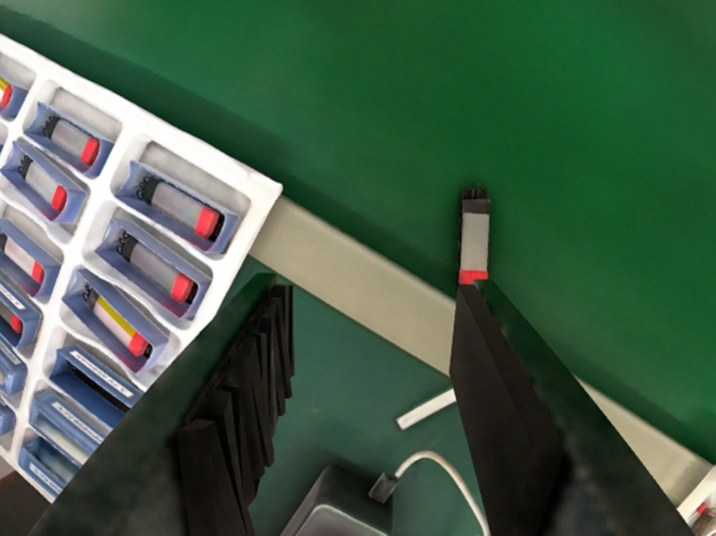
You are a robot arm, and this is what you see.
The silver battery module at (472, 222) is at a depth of 11.0 inches.
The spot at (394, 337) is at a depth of 10.9 inches.
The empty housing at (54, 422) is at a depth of 10.8 inches.
